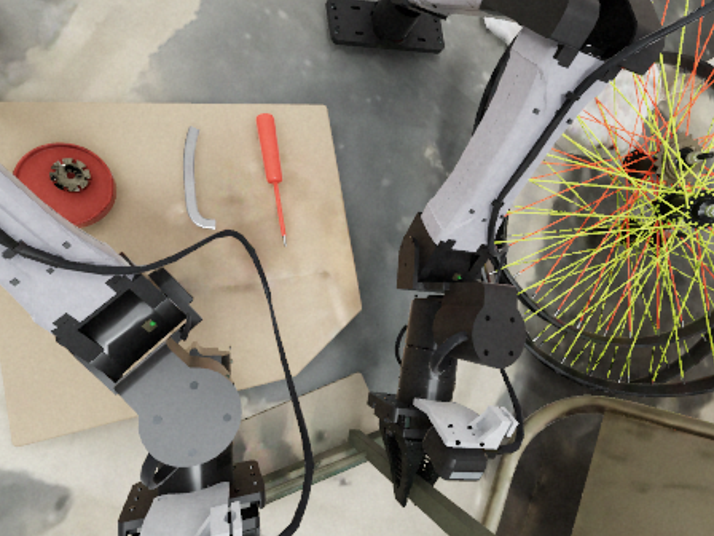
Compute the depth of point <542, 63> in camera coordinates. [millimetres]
approximately 266 millimetres
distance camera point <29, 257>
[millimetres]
approximately 218 millimetres
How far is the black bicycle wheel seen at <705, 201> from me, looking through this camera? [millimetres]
approximately 498 millimetres
